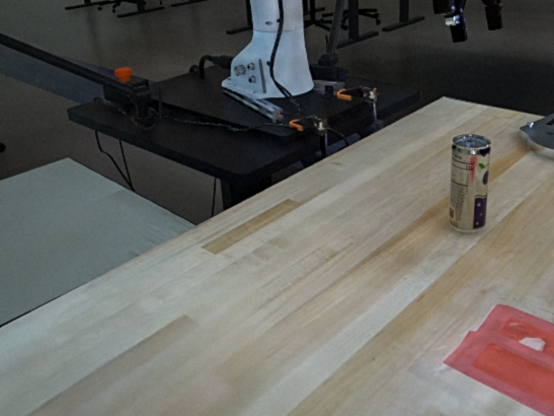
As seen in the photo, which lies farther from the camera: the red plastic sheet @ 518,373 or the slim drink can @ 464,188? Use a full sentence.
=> Comparing the red plastic sheet @ 518,373 with the slim drink can @ 464,188, the object at greater depth is the slim drink can.
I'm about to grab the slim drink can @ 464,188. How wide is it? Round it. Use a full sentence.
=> A gripper closing on the slim drink can @ 464,188 needs an opening of about 5 cm.
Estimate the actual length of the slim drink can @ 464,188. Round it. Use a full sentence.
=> Judging from the image, the slim drink can @ 464,188 is about 14 cm long.
